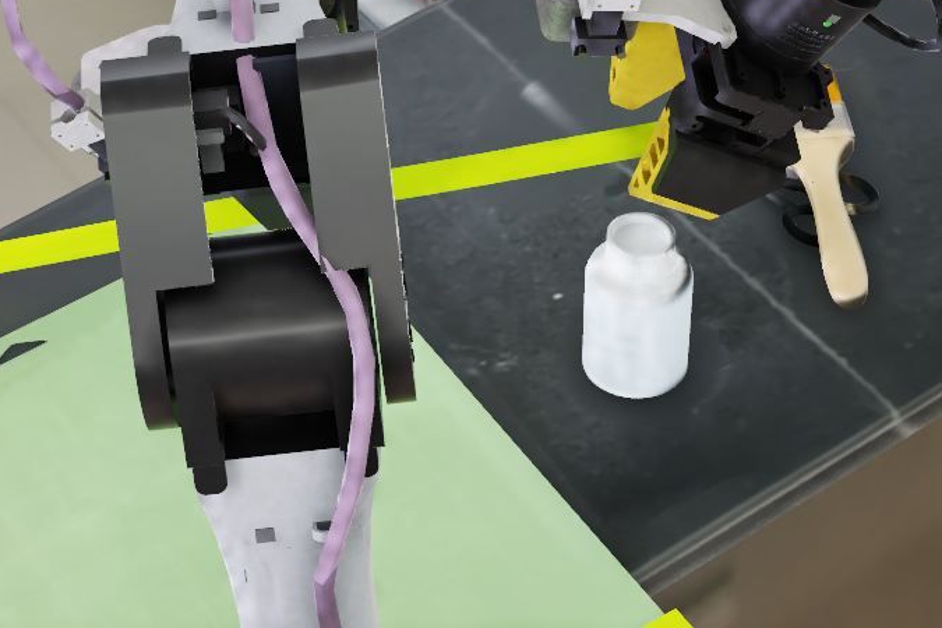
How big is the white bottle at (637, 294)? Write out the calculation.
Physical size ≈ 9.3 cm
Edges: (634, 397), (641, 212)
Apparent size = √((641 − 634)² + (397 − 212)²) = 185 px
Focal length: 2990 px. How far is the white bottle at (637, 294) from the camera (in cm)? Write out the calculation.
Depth = focal length × physical size ÷ apparent size = 2990 × 9.3 ÷ 185 = 150.3 cm
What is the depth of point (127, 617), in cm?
137.6
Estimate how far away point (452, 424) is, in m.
1.441
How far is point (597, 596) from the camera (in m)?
1.362
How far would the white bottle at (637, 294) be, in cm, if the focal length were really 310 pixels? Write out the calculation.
Depth = focal length × physical size ÷ apparent size = 310 × 9.3 ÷ 185 = 15.6 cm
